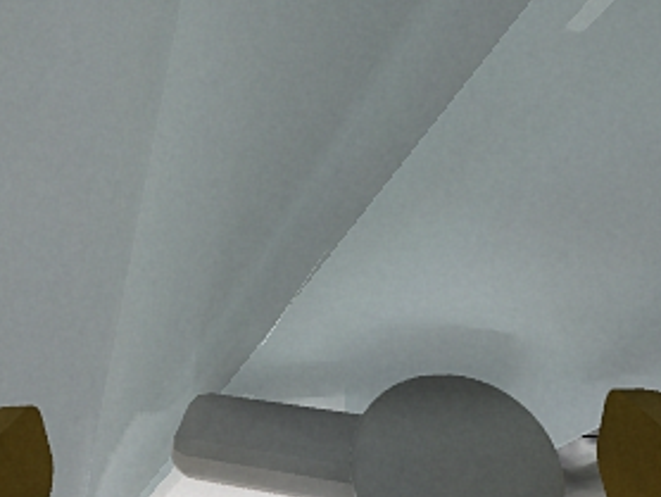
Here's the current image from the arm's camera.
Question: distance camera the surface at [312, 200]
Report lengths in inches. A rough figure will do. Return JSON.
Answer: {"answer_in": 3}

Question: If I'm looking through this camera, how far away is the surface at [3, 348]? Report lengths in inches. A rough figure will do. Return JSON.
Answer: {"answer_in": 9}

Question: What's the camera's distance to the surface at [305, 86]? Report lengths in inches. A rough figure will do. Return JSON.
Answer: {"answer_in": 3}

Question: In this picture, how far from the camera is the surface at [227, 17]? Report lengths in inches. A rough figure will do. Return JSON.
Answer: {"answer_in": 6}

